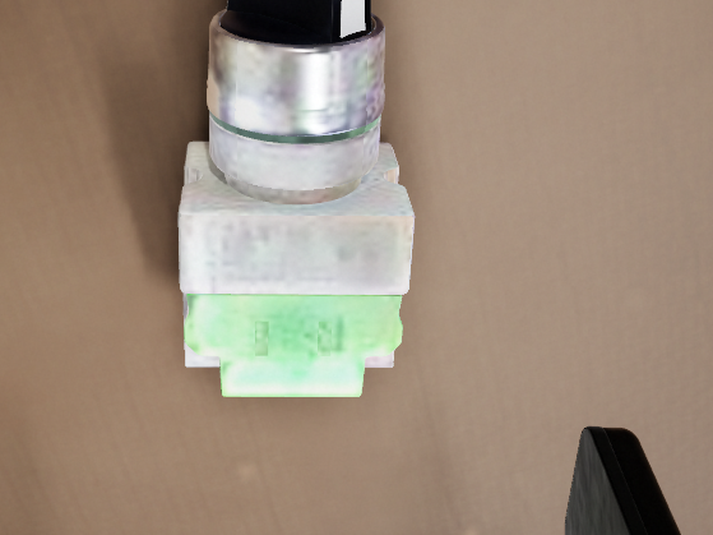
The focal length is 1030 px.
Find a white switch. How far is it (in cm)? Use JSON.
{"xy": [287, 109], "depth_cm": 15.3}
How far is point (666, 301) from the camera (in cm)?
20.5
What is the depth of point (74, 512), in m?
0.228
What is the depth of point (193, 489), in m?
0.225
